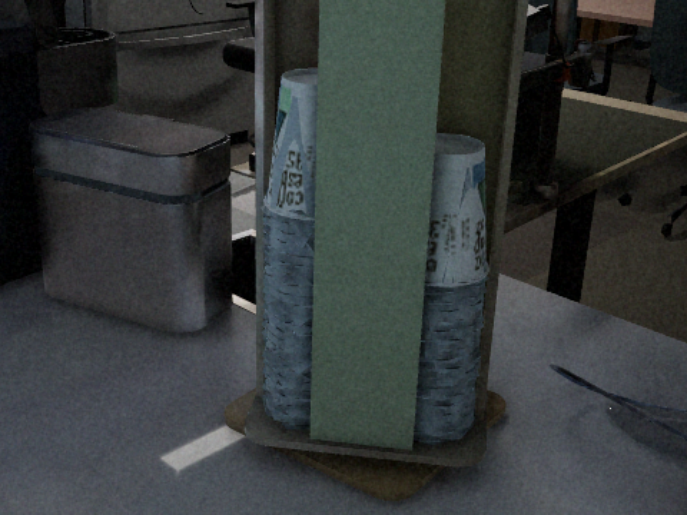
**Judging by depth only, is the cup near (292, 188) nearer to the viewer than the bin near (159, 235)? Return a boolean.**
true

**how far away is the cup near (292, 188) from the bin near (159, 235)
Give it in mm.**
325 mm

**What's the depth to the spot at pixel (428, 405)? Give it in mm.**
850 mm

